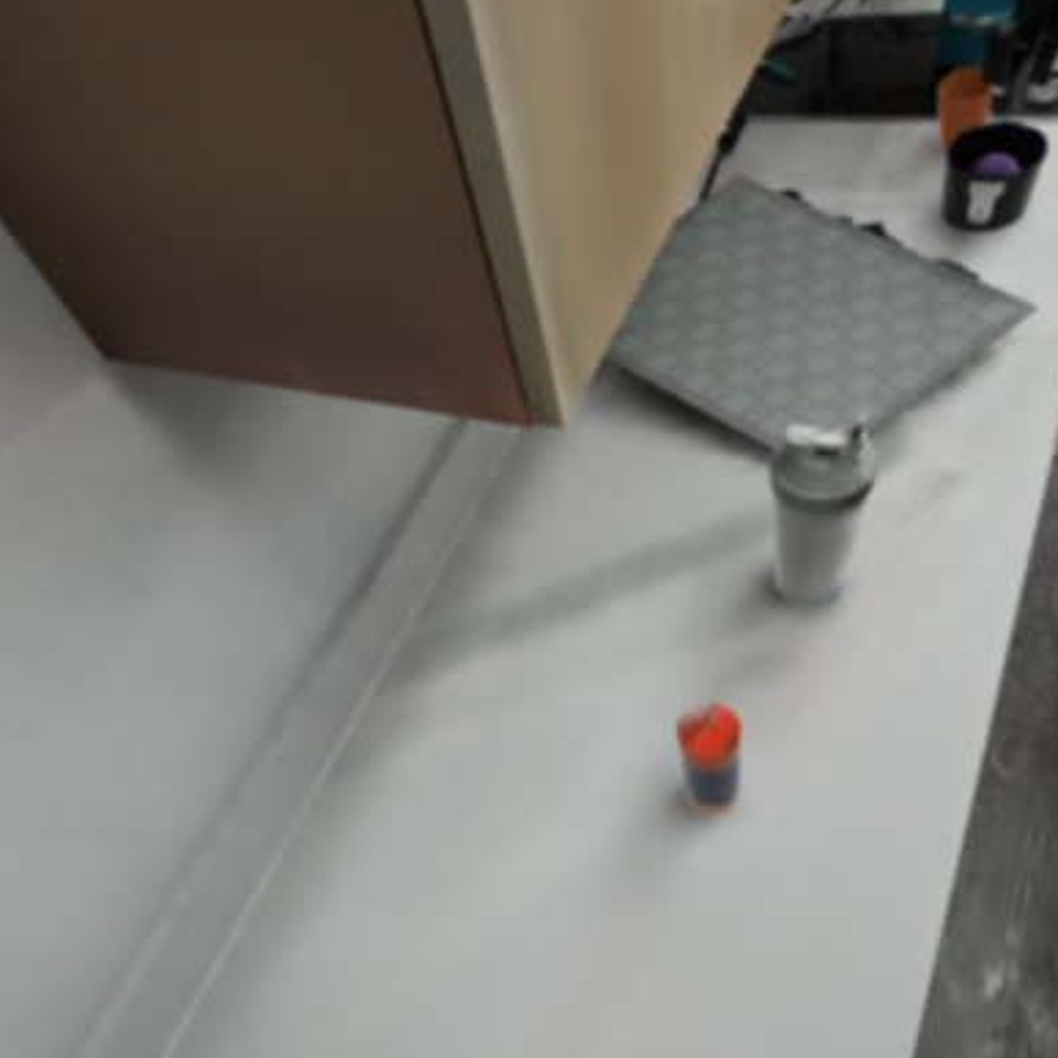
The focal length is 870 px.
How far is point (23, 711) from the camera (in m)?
0.627
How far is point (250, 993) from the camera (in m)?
0.860
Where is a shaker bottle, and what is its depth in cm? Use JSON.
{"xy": [834, 502], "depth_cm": 76.7}
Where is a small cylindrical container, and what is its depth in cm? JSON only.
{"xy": [714, 793], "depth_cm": 79.2}
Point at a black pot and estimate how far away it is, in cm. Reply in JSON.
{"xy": [1012, 198], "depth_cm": 110.0}
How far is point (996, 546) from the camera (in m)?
0.909
